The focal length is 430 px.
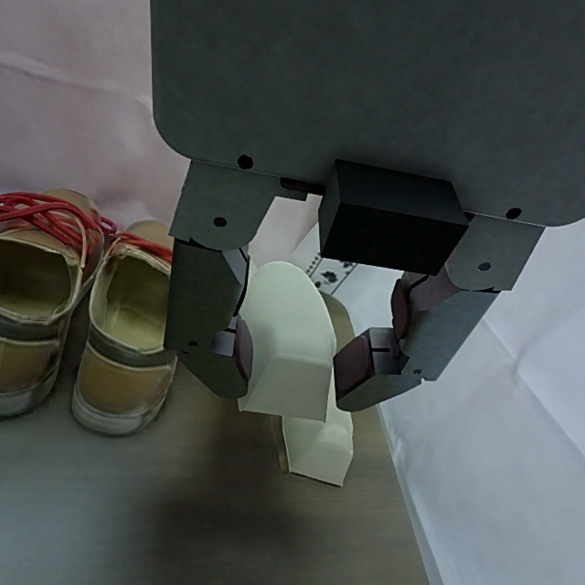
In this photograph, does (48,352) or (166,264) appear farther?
(166,264)

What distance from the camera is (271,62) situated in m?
0.12

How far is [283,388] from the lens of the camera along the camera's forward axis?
267 mm

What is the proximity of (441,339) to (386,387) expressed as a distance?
0.05 metres

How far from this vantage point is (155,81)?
121 mm

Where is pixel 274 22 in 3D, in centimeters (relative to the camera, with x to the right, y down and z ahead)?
(-0.5, -6.8, 11.0)

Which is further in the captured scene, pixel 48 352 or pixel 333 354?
pixel 48 352

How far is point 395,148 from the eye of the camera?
0.14 metres

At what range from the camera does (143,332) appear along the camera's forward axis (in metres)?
0.43

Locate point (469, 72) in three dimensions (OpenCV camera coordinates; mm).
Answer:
(48, -60, 119)

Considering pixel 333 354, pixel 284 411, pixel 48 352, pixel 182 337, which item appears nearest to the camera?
pixel 182 337

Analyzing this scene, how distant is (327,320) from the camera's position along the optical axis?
12.06 inches

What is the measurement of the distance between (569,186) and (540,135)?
0.03 meters

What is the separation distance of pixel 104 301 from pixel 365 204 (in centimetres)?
35.4

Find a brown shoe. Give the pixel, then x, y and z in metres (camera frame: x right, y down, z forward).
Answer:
[132, 293], at (-0.169, 0.001, 0.458)

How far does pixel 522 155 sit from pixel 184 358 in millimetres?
178

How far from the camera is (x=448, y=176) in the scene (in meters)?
0.14

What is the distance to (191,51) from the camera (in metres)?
0.12
